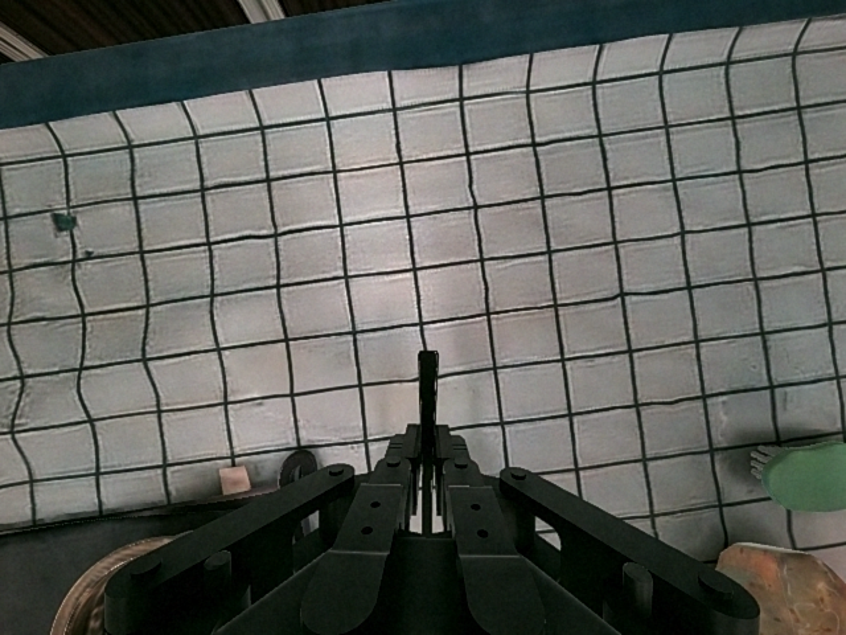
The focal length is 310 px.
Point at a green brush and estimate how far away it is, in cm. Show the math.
Pixel: (817, 484)
Opposite edges: (798, 447), (798, 511)
Size in the image = 511 - 447 = 64 px
True size ~ 3.9 cm
Distance from the camera = focal length * true size / size in the image = 310 * 3.9 / 64 = 18.9 cm
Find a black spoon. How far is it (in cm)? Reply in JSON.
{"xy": [426, 409], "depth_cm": 14.7}
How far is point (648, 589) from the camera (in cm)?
6.1
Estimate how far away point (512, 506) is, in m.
0.10
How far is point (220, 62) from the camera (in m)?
0.22
